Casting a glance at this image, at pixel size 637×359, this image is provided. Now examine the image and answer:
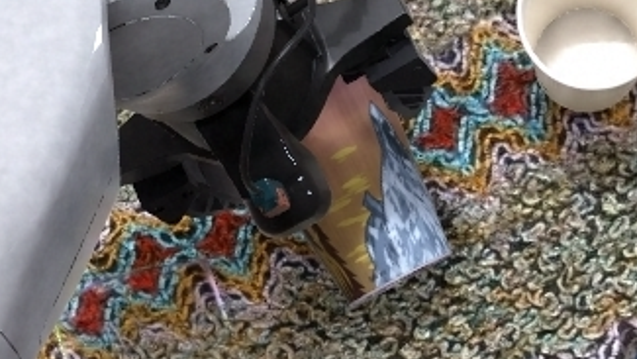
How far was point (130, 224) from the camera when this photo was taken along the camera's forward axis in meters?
1.05

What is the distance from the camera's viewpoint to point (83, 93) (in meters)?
0.67

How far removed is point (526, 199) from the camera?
1.04 meters

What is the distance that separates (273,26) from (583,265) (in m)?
0.28

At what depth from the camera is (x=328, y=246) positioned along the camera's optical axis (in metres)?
0.99

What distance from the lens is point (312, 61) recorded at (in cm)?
86.8

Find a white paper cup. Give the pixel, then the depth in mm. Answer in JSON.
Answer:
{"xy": [585, 59], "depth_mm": 1047}

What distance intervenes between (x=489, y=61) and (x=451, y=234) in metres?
0.09

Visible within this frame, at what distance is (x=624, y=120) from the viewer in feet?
3.43

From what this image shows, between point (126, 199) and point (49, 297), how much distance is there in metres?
0.38

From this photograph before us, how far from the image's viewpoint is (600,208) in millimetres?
1033

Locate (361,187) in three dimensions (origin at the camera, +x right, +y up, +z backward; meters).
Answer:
(0.020, -0.004, -0.980)

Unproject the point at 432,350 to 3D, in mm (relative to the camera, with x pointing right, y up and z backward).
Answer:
(56, -85, -1026)

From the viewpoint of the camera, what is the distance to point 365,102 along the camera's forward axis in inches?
38.91
